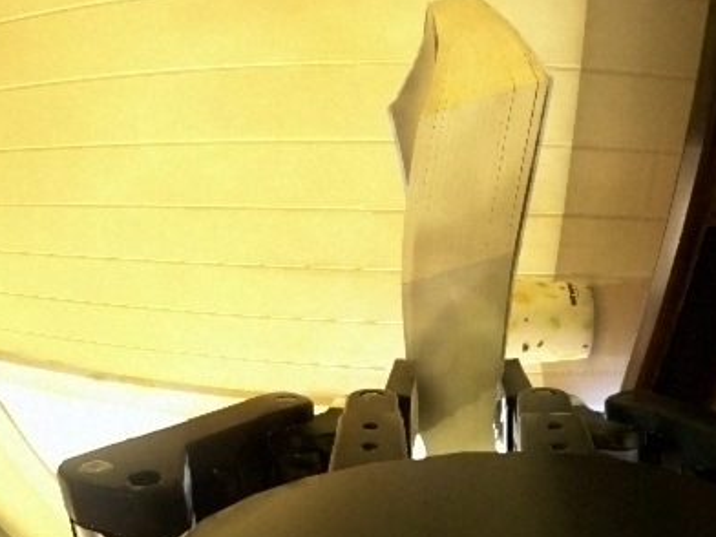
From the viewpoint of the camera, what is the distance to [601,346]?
39.4 cm

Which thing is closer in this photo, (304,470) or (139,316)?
(304,470)

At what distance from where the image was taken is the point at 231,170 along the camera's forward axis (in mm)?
632

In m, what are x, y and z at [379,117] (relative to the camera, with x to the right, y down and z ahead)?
(0.019, -0.149, 0.565)

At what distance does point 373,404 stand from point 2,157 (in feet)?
2.489

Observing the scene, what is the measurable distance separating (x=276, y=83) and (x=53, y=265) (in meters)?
0.464

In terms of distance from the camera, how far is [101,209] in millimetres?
698

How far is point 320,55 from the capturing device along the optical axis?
1.755 feet

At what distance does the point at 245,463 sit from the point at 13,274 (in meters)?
0.868

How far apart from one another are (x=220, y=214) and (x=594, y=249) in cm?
42.7

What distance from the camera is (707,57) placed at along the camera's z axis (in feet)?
0.683

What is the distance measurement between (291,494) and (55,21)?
26.63 inches

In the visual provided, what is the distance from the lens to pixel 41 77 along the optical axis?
0.597 m

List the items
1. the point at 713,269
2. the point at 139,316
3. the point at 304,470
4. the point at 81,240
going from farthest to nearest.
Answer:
1. the point at 139,316
2. the point at 81,240
3. the point at 713,269
4. the point at 304,470

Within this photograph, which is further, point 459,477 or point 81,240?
point 81,240

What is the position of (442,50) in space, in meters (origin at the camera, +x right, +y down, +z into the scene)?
(0.025, -0.066, 0.165)

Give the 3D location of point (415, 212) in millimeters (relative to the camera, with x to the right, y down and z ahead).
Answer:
(12, -12, 124)

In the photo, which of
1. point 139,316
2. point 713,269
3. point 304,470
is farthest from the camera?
point 139,316

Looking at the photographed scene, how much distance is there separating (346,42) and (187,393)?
1.934 feet

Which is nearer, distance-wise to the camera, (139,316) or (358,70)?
(358,70)

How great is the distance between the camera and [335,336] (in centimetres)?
76.2

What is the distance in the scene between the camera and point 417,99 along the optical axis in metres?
0.141

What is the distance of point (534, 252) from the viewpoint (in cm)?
63.2
